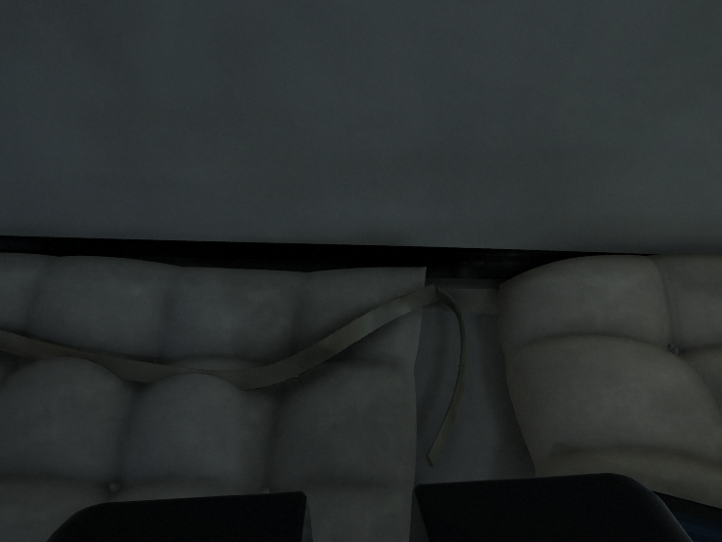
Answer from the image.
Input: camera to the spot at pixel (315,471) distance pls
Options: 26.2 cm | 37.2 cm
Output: 26.2 cm
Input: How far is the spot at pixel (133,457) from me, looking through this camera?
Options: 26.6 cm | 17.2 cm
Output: 26.6 cm
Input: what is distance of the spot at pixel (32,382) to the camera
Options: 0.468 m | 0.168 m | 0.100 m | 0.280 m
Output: 0.280 m
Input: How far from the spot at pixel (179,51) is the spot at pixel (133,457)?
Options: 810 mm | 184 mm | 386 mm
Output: 184 mm
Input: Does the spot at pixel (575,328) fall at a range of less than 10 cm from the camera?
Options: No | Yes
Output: No
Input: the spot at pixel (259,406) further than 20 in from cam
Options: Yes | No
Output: No
